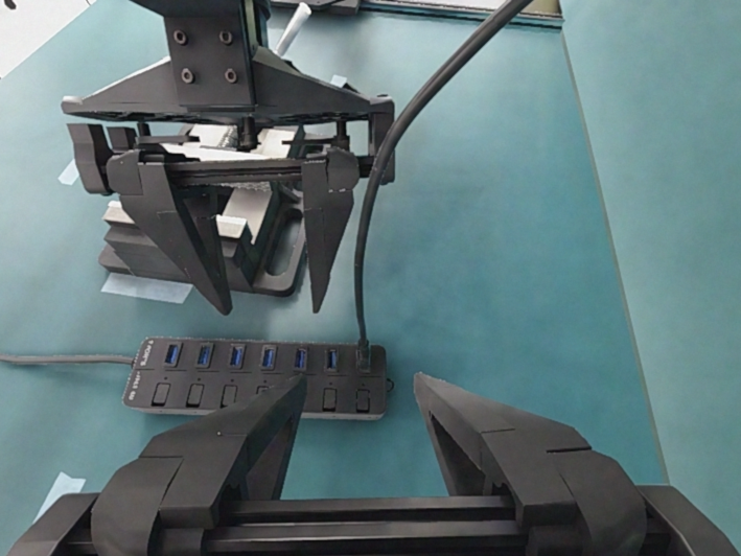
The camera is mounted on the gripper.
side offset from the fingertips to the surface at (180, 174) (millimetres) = 88 to the left
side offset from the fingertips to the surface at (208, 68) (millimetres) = 58 to the left
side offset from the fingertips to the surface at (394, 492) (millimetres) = 22 to the right
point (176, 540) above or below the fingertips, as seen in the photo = below
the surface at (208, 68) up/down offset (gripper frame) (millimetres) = 133 up
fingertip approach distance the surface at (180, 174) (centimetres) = 3.3
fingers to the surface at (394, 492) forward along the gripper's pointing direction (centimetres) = 1.3
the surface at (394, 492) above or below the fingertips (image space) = below
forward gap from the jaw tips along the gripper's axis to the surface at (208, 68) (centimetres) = 0.9
